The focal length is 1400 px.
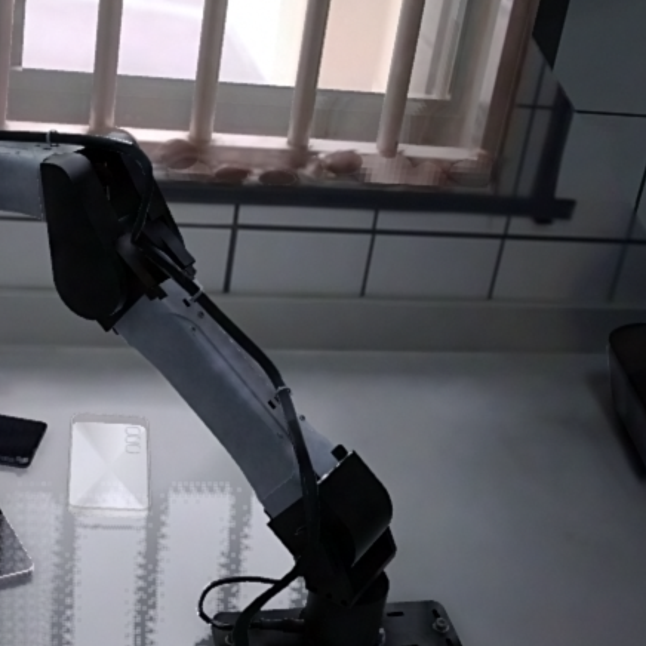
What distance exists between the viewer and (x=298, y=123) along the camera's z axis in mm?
1437

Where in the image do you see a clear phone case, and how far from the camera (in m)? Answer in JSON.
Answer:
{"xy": [107, 477], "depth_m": 1.278}

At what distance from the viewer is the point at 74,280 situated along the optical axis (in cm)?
106.4

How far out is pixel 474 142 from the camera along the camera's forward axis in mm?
1518

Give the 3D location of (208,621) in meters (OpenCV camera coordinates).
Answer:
(-0.090, 0.235, 1.099)

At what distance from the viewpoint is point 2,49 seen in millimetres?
1331

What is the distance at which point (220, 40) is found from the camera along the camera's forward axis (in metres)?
1.374

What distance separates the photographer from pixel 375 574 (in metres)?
1.090

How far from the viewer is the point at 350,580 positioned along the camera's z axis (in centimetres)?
107.6

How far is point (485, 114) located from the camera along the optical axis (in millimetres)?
1493
